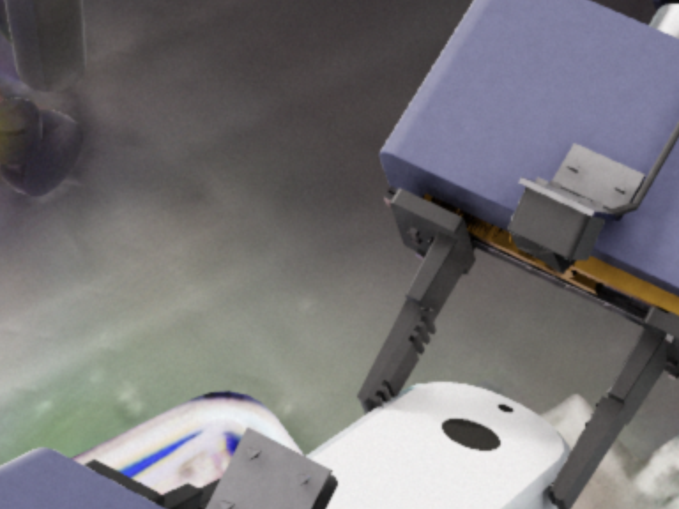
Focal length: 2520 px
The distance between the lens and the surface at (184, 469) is 4.4 feet.
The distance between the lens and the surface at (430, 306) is 2.8 feet.
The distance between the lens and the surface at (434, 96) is 2.8 feet.
